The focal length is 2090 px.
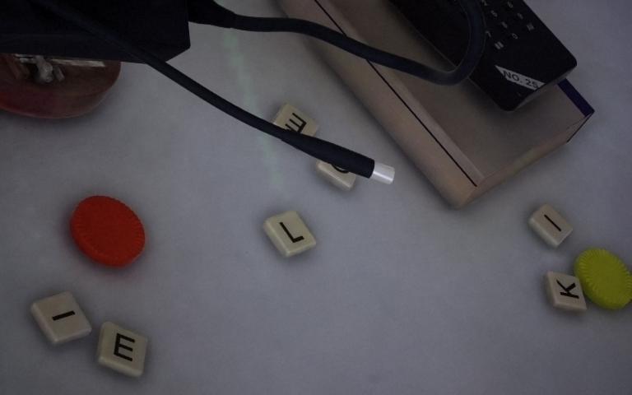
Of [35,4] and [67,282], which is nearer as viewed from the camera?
[35,4]

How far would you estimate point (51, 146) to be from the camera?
2.882 feet

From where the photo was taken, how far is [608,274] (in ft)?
3.319

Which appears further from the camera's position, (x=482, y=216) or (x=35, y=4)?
(x=482, y=216)

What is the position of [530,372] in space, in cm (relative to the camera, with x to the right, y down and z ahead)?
(9.8, 8.0, 95.0)

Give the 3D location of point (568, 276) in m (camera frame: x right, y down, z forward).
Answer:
(0.120, 0.038, 0.996)

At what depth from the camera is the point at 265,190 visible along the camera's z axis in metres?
0.930

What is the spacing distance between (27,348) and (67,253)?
5.5cm

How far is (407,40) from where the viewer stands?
3.284 ft

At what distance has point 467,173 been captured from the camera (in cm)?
97.4

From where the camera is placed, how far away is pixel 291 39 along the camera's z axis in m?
1.003

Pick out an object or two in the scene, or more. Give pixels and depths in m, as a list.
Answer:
- yellow disc (604, 283): 1.006 m
- red disc (123, 243): 0.858 m

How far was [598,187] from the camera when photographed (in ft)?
3.478

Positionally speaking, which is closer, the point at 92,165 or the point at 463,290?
the point at 92,165

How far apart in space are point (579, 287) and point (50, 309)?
29.0 cm

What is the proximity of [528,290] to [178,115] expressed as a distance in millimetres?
188

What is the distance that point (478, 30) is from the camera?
0.641m

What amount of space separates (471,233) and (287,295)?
0.126 m
